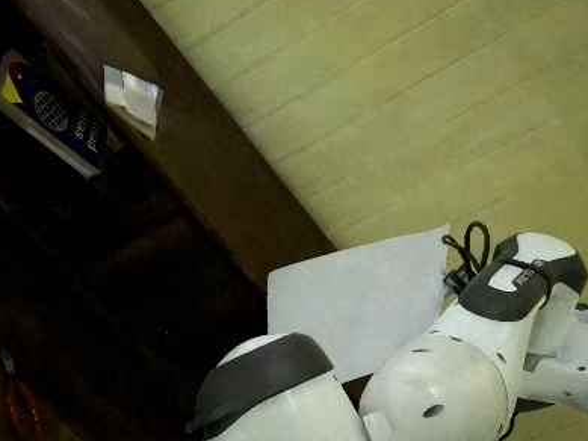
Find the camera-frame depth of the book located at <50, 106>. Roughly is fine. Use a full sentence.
Along the camera's viewing axis, the book located at <50, 106> is 1.6 meters out.
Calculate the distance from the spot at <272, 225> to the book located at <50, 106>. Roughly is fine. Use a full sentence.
The actual distance between the spot at <272, 225> and the book located at <50, 106> is close to 0.4 meters.
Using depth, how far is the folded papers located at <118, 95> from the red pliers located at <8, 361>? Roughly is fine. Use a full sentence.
The straight-line distance between the folded papers located at <118, 95> and the red pliers located at <8, 361> is 0.4 meters.
